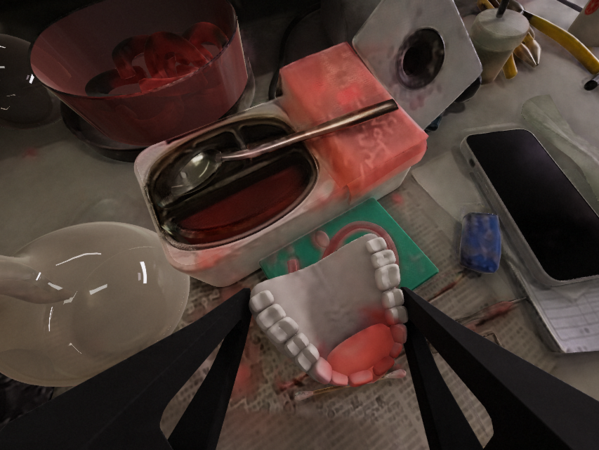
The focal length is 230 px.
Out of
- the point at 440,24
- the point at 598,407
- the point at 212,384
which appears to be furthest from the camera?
the point at 440,24

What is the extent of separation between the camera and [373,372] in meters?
0.087

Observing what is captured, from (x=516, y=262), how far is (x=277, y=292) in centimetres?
18.6

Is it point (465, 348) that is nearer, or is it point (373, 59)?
point (465, 348)

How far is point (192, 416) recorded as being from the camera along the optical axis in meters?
0.086

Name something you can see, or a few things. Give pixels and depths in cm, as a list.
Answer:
- small blue eraser [475, 227]: 16.8 cm
- black smartphone [560, 229]: 16.0 cm
- denture model [341, 344]: 9.7 cm
- metal spoon [202, 176]: 17.6 cm

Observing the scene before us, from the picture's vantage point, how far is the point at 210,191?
0.517 feet

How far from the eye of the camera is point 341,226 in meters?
0.175

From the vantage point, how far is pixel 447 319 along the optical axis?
0.073 meters

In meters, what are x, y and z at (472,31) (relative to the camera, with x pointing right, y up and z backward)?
(0.182, 0.203, -0.224)

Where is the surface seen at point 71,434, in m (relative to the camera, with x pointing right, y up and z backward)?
(-0.039, -0.037, -0.044)

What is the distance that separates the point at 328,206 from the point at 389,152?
0.184 ft

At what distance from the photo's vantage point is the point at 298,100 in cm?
16.7

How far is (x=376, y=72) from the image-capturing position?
7.26 inches

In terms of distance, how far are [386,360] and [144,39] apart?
1.230 feet

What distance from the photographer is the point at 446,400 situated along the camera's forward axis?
0.254 feet

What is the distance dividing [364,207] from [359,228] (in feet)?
0.064

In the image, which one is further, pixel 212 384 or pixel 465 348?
pixel 212 384
